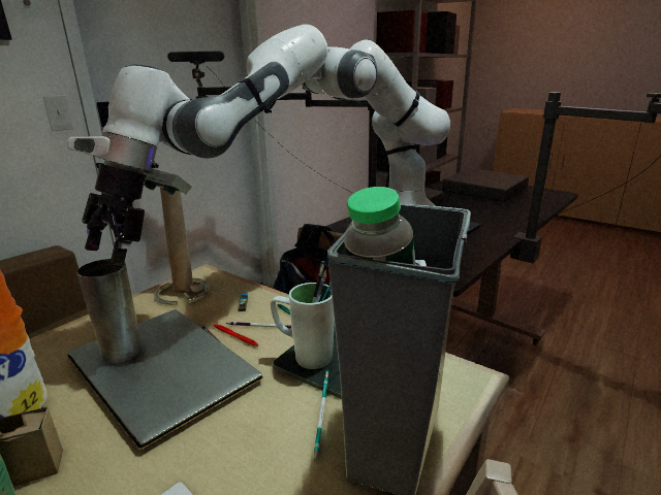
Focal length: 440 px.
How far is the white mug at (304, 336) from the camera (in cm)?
84.4
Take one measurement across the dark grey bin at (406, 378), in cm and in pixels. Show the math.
Real span ≈ 41.2 cm
Edges: (357, 482), (404, 204)
Span in the image = √((404 - 357)² + (482 - 204)²) = 282 px
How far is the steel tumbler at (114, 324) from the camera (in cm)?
85.9
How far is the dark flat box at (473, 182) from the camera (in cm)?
199.7
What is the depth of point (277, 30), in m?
2.313
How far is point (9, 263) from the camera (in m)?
1.493
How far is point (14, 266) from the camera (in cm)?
147.8
